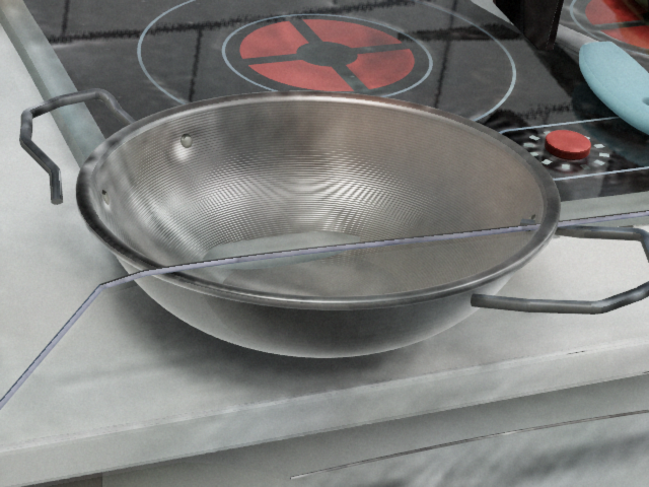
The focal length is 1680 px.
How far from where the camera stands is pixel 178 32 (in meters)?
0.483

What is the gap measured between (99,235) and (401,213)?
85 millimetres

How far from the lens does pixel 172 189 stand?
0.378 m

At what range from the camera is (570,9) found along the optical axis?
0.521 meters

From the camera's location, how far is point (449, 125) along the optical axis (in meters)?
0.384

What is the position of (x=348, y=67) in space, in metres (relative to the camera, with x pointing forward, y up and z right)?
(0.470, 0.049, 0.007)

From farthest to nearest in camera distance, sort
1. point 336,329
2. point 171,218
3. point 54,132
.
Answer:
point 54,132
point 171,218
point 336,329

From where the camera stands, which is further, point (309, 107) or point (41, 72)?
point (41, 72)

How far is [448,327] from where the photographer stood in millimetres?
334

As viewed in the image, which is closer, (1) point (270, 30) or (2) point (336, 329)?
(2) point (336, 329)

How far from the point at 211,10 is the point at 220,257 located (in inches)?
5.76

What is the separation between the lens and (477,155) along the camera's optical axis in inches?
14.91

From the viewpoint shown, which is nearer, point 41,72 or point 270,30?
point 41,72

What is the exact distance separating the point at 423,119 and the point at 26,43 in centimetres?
13.5

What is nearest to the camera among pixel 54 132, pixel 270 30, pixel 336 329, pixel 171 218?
pixel 336 329

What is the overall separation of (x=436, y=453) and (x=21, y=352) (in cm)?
9.4

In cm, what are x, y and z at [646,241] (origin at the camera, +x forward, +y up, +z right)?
(33.7, 0.0, 6.5)

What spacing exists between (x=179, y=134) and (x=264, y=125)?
0.071ft

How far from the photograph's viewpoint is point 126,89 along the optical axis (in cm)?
44.7

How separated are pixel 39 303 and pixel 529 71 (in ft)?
0.585

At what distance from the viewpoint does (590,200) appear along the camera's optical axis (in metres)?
0.409

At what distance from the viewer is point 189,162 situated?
0.383m

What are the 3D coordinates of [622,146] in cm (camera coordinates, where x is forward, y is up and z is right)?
(43.9, 2.5, 7.8)
